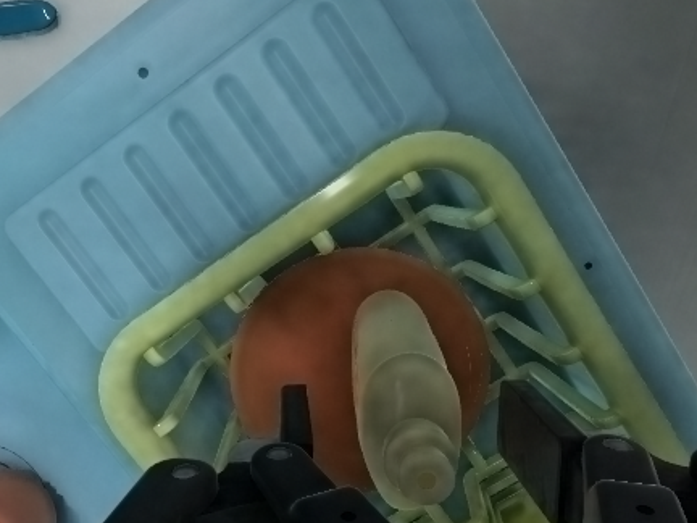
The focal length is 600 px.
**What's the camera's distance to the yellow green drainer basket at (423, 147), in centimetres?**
16.9 centimetres.

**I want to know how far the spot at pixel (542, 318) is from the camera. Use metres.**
Close to 0.233 metres.

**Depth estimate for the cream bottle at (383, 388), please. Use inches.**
It's roughly 6.4 inches from the lens.

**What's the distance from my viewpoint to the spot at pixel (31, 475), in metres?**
It's 0.247 metres away.

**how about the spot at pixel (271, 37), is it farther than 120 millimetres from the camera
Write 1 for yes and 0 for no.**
1

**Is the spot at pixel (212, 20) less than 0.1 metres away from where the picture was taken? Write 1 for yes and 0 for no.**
0

